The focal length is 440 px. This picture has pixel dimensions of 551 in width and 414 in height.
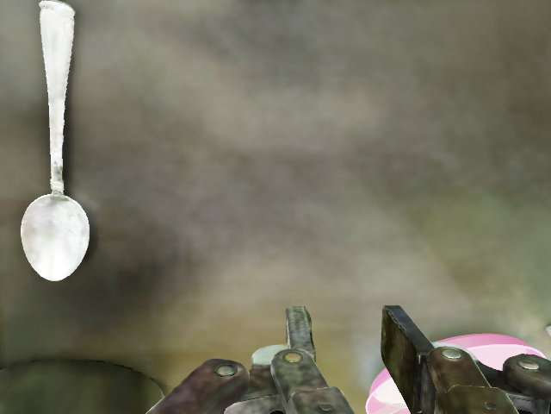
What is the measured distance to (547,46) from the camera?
0.717ft

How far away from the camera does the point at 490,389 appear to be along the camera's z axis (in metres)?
0.099

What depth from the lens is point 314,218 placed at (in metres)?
0.283

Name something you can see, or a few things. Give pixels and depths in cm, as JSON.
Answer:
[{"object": "silver metal spoon", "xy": [68, 236], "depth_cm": 26.0}]

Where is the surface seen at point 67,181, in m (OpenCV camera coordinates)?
(-0.114, -0.014, 0.239)

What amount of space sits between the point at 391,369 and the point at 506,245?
0.220 metres

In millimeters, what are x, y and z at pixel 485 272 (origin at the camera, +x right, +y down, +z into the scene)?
(169, 52, 350)

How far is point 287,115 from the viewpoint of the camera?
227 mm

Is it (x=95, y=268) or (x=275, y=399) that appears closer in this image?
(x=275, y=399)

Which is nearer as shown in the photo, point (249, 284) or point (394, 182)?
point (394, 182)

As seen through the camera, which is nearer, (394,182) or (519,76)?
(519,76)

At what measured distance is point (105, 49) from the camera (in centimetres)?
19.3

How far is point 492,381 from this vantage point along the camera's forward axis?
0.119m

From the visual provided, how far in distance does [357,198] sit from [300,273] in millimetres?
79

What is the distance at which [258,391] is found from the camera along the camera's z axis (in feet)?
0.374

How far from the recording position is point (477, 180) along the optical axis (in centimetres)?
27.8

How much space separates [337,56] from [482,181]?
0.136 m

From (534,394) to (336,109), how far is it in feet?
0.516
